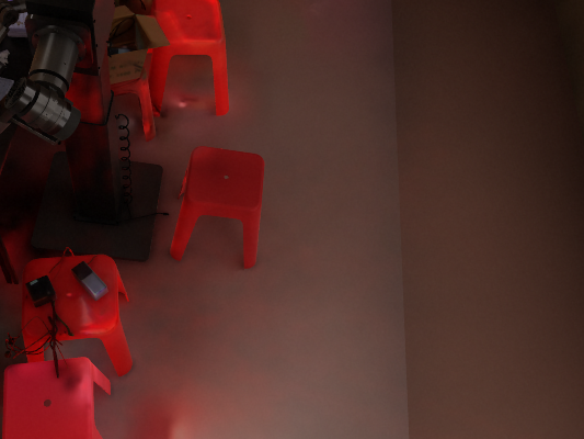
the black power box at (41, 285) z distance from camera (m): 2.20
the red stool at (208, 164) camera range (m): 2.60
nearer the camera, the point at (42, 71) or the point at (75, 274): point at (42, 71)
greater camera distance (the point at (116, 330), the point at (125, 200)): point at (125, 200)
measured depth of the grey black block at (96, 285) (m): 2.24
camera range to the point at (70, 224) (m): 2.82
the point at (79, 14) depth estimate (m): 1.74
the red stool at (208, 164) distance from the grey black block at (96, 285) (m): 0.66
